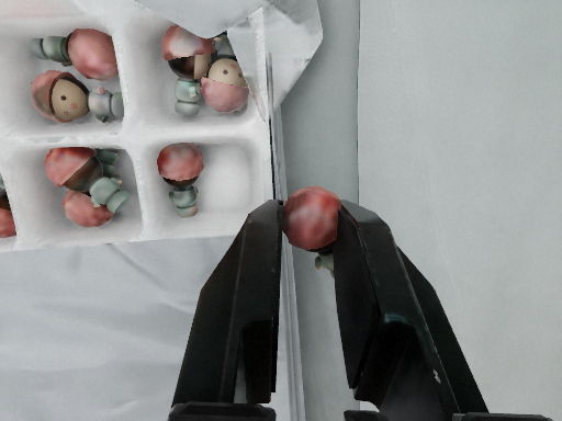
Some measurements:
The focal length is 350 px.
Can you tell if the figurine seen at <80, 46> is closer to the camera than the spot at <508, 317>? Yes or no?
yes
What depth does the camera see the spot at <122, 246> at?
13.2 centimetres
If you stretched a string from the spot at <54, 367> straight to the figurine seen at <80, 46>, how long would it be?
12.7 centimetres
